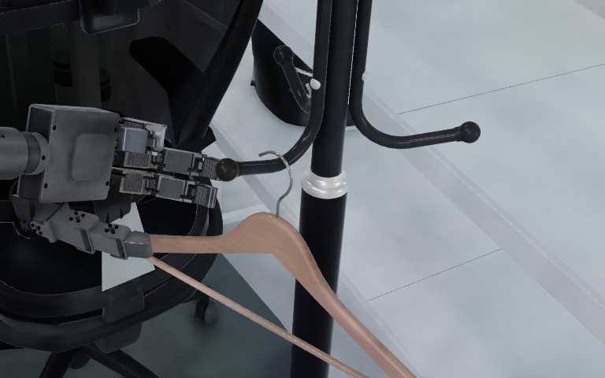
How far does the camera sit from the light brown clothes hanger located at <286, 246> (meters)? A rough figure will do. 0.9 metres
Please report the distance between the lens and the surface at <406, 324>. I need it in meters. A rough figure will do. 1.8 metres
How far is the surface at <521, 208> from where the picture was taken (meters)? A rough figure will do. 1.4 metres
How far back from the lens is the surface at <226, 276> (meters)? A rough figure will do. 2.3 metres
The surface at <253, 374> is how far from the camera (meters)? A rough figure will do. 2.1 metres
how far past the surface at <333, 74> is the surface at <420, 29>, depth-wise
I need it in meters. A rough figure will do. 0.9 metres
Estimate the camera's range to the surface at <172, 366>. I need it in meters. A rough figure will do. 2.1 metres
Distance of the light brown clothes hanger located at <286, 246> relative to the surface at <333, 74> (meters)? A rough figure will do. 0.2 metres
